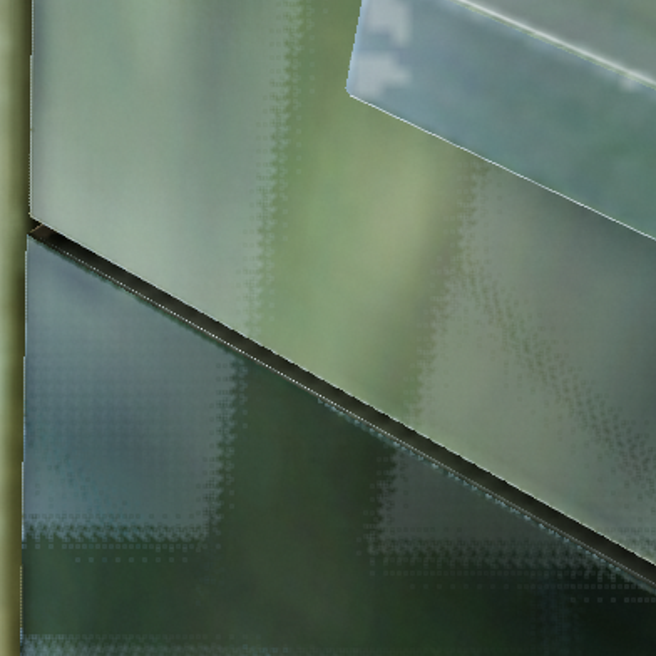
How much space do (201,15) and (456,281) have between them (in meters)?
0.04

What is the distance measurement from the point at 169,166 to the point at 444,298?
0.04m

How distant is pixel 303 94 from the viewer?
172mm

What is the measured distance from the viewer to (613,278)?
0.16 meters

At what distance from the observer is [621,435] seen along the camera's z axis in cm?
17.1

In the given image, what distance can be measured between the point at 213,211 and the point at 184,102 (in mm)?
15

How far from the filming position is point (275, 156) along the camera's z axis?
0.587 feet

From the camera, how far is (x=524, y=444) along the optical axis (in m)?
0.18

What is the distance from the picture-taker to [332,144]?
0.17 meters

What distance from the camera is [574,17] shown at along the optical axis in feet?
0.39

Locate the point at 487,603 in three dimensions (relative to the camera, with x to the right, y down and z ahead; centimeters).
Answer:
(2.2, 3.8, 19.8)

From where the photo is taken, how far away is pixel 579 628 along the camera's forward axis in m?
0.19

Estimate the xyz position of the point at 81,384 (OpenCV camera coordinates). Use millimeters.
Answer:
(-39, 9, 225)

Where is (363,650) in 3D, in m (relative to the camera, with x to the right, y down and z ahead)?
(0.005, 0.049, 0.219)

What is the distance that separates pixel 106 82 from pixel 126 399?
0.05m

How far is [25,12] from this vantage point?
0.20m

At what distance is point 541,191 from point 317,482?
6.4cm

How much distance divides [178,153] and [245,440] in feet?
0.15
